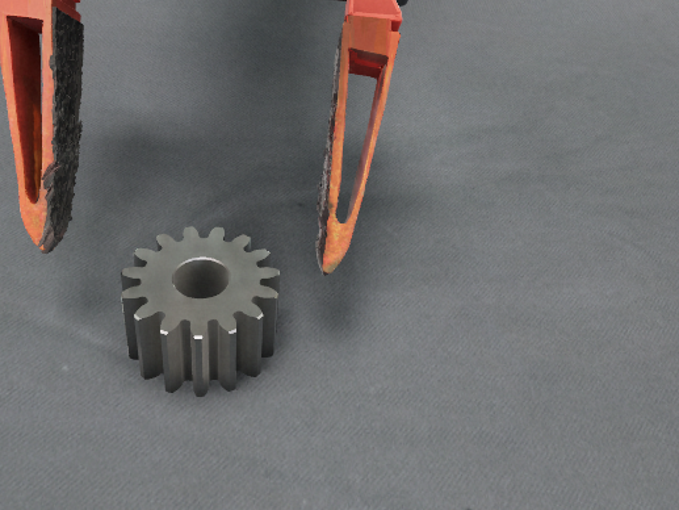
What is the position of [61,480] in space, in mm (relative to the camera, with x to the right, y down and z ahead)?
(-68, 55, 206)

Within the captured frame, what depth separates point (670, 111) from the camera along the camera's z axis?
360 millimetres

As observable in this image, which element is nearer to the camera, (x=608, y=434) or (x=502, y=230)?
(x=608, y=434)

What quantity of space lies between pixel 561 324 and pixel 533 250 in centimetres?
3.4

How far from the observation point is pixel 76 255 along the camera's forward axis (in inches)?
10.30

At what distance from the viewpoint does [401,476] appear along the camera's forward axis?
214 millimetres

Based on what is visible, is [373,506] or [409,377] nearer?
[373,506]

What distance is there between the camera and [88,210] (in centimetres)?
27.7

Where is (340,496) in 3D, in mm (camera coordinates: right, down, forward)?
(0, 61, 209)

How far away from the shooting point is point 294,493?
8.21 inches

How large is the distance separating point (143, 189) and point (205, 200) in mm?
22

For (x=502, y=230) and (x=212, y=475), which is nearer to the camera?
(x=212, y=475)

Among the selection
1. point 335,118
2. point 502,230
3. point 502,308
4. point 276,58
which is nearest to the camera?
point 335,118

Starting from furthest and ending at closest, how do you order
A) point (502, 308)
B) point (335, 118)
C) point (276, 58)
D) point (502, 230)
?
point (276, 58) → point (502, 230) → point (502, 308) → point (335, 118)

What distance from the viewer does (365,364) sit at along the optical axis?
0.240 metres

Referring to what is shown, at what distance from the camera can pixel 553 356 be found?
248 millimetres

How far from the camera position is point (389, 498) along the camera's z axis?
209mm

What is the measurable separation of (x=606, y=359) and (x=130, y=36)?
0.795 feet

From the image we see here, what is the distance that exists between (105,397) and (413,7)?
265mm

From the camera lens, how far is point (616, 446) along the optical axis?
22.7 cm

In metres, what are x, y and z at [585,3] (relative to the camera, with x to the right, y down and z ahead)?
(0.133, -0.137, 0.432)

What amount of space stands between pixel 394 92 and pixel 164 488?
0.202 meters

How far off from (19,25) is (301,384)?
0.390 ft
